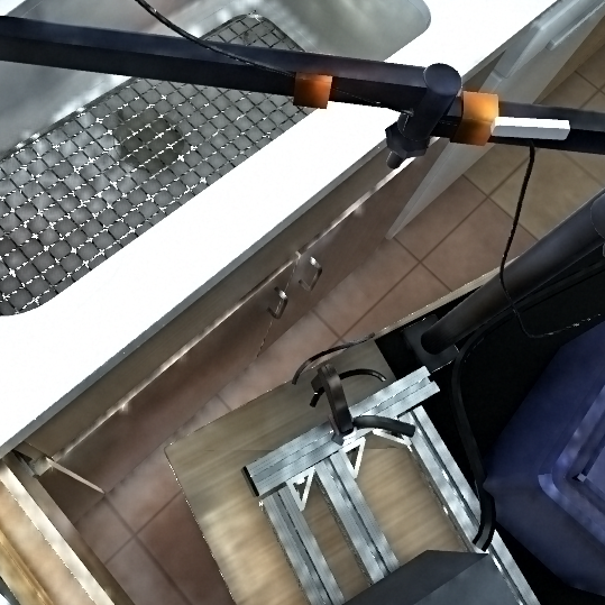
**Question:** Let me know the depth of pixel (437, 204). In m, please.
**Answer:** It's about 1.840 meters away.

**Question:** Of the cupboard door seen at (207, 364) and the storage tub seen at (594, 408), which lies nearer to the camera?
**Answer:** The storage tub, it seems.

**Question:** So how far is pixel (265, 539) from the storage tub seen at (594, 408) (m)?
**Answer:** About 0.409 meters.

**Question:** what depth is pixel (265, 539) at
In m, please.
**Answer:** Maybe 0.759 meters.

**Question:** How far away does pixel (478, 537) sit from the point where this was shot (m)?
**Answer:** Looks like 0.717 meters.

**Question:** From where this photo was taken, how far away is pixel (588, 274) (m)?
**Answer:** I'd say 0.934 meters.

**Question:** Camera distance of pixel (478, 29) (m)?
**Answer:** About 0.848 meters.

**Question:** Along the viewing direction, how far away is pixel (516, 330) (m)?
**Answer:** Maybe 0.903 meters.

